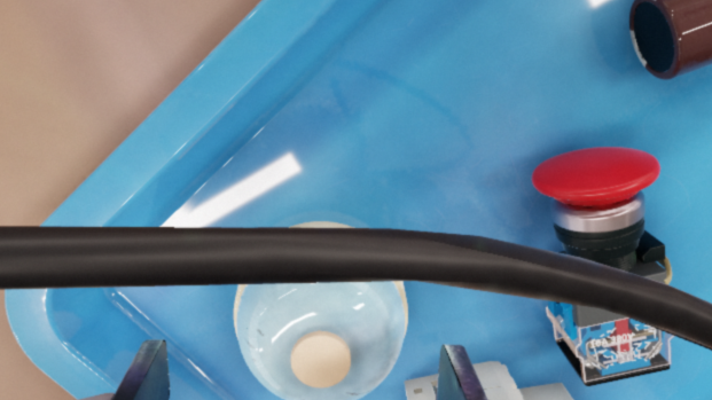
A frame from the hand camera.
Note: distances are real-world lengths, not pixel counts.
distance from the spot at pixel column 656, row 116 to the spot at pixel column 163, row 217 is roughly 18.5 cm
The picture puts the spot at pixel column 142, row 354 at a depth of 16.7 cm.
The straight-line distance between the spot at pixel column 507, row 377 and the spot at pixel column 142, row 354 is 14.0 cm.
The spot at pixel column 163, row 217 sits 22.0 cm from the camera.
The z-distance from the camera to the spot at pixel column 507, row 377 is 23.4 cm.
The distance from the camera to the spot at pixel column 178, row 69 is 20.9 cm.
Looking through the camera, the spot at pixel column 95, row 28 is about 20.3 cm away.
Taking depth into account, the spot at pixel column 502, row 9 and the spot at pixel column 178, row 69 are 11.6 cm apart.
